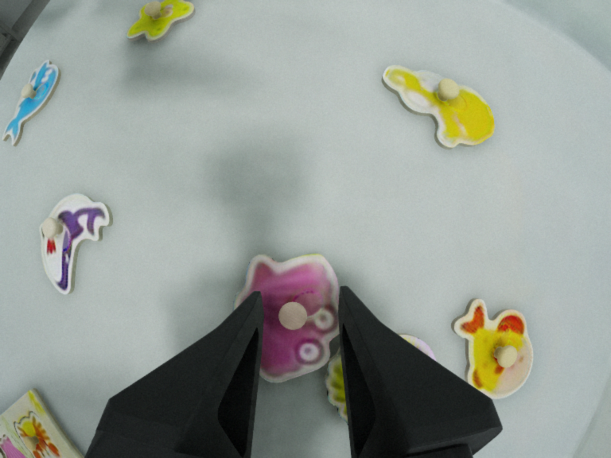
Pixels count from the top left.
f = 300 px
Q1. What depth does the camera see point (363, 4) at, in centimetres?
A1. 15.0 centimetres.

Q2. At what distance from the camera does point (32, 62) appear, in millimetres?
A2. 152 millimetres.

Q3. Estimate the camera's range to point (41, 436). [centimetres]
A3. 11.6 centimetres.

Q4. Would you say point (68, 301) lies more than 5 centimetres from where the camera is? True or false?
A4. True.

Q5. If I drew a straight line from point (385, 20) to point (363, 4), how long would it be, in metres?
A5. 0.019 metres.

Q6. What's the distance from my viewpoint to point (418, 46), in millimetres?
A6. 147 millimetres.

